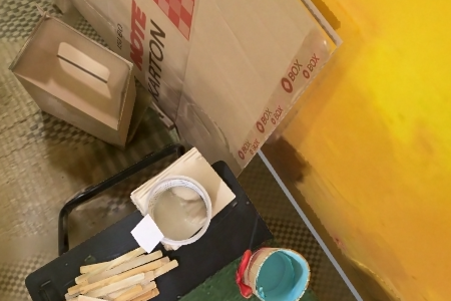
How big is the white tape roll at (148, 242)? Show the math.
Actual size ≈ 9.5 cm
Edges: (164, 241), (191, 178)
Size in the image = √((191 − 164)² + (241 − 178)²) = 69 px
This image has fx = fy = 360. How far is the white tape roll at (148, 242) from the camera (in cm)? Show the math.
Depth = focal length × actual size ÷ size in the image = 360 × 9.5 ÷ 69 = 49.6 cm
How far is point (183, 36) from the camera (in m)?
0.59
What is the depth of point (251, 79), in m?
0.47
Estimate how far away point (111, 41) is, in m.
0.89
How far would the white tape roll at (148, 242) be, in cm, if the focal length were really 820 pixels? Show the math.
Depth = focal length × actual size ÷ size in the image = 820 × 9.5 ÷ 69 = 112.9 cm
